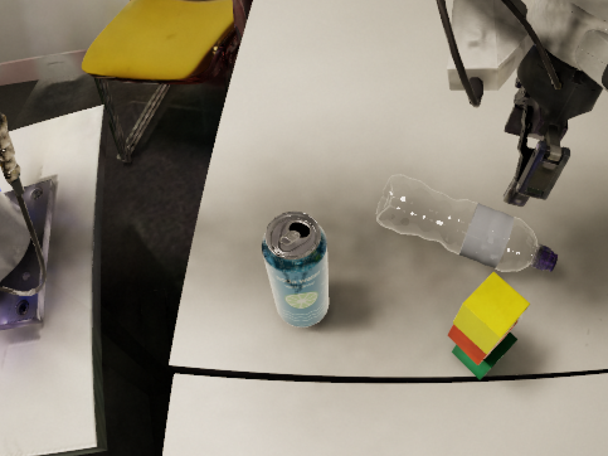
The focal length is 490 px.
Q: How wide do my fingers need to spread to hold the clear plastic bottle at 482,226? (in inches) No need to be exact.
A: 3 in.
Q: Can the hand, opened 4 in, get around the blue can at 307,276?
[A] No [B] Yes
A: B
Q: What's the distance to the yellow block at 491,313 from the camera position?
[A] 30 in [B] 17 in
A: B
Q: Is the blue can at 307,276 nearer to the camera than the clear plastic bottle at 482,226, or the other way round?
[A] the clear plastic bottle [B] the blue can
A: B
